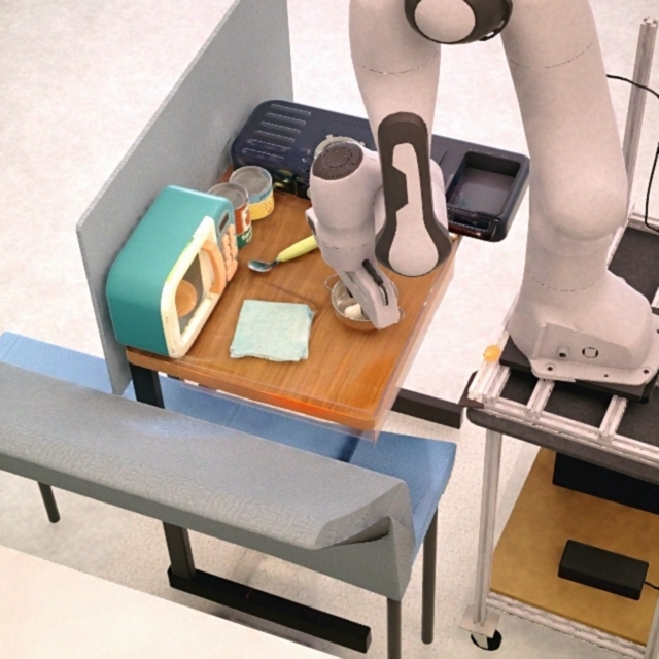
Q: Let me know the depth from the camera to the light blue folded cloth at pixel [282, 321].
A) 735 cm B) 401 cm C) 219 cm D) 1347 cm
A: C
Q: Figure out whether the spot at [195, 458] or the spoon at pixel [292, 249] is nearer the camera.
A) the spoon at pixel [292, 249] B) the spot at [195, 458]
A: B
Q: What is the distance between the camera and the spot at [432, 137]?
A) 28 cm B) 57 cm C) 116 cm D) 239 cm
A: D
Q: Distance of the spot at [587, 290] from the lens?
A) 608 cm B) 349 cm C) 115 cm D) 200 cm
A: D
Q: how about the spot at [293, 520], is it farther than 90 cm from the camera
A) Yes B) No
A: A
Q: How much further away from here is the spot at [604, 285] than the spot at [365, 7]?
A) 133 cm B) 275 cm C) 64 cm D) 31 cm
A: D
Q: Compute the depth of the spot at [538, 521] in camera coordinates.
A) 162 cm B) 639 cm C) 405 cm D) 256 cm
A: D
